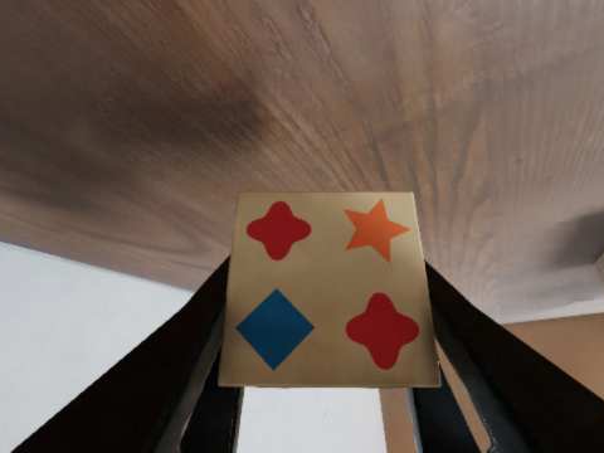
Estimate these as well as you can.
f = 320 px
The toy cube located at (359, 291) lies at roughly 78 millimetres from the camera.
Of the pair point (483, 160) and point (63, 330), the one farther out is point (63, 330).
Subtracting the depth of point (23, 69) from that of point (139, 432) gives -83 millimetres.
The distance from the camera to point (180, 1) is 109 millimetres.
